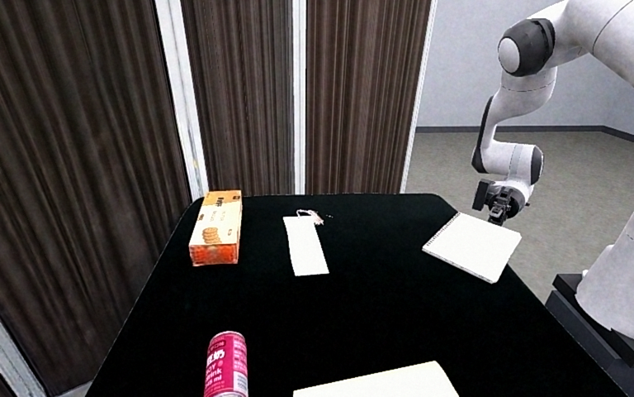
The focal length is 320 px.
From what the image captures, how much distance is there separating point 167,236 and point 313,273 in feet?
1.665

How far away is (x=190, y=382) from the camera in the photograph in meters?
0.428

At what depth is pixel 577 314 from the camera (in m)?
0.548

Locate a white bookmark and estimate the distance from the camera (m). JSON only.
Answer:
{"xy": [297, 228], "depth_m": 0.753}

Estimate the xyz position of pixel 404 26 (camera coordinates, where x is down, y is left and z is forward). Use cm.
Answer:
(-61.9, -31.8, 115.4)

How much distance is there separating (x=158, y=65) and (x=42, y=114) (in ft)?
0.809

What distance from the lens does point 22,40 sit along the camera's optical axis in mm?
582

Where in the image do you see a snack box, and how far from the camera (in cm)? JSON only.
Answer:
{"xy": [224, 217], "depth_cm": 69.5}

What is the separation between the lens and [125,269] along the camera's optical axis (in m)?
0.864

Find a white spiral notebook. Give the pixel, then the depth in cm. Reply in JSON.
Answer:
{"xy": [487, 242], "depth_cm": 70.7}

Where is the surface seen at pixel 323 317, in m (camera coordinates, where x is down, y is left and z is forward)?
(0.196, -0.010, 0.528)

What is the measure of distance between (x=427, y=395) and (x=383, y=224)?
0.414 metres

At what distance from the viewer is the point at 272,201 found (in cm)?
86.9

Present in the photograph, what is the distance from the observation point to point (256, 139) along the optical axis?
1.051 metres

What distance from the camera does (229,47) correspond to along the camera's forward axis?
0.862m

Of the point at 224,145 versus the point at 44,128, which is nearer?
the point at 44,128

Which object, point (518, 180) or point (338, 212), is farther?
point (518, 180)

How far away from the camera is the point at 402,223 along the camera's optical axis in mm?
785

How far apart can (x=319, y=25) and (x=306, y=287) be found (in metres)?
0.893

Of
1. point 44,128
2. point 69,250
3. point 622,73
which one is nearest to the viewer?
point 622,73

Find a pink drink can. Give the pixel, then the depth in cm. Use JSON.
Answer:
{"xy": [233, 360], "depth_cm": 40.3}
